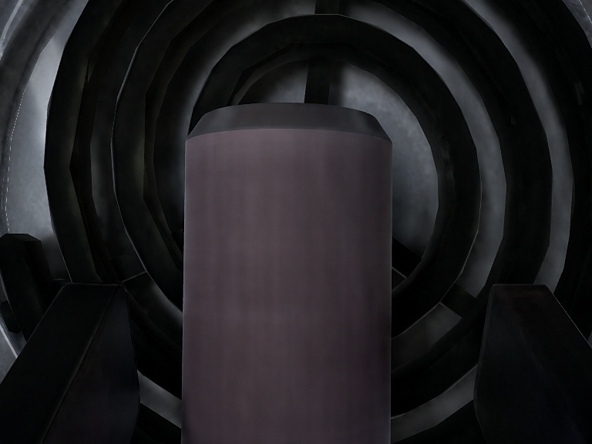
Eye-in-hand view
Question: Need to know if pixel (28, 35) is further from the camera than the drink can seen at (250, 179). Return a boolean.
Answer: True

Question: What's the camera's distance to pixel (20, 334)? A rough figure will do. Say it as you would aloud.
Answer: Ten centimetres.

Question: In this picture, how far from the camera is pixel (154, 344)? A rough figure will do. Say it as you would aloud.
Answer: Ten centimetres.

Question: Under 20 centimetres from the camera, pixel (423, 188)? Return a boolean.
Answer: True

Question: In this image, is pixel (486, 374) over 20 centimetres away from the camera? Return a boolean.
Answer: False

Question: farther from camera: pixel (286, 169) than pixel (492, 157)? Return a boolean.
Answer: False

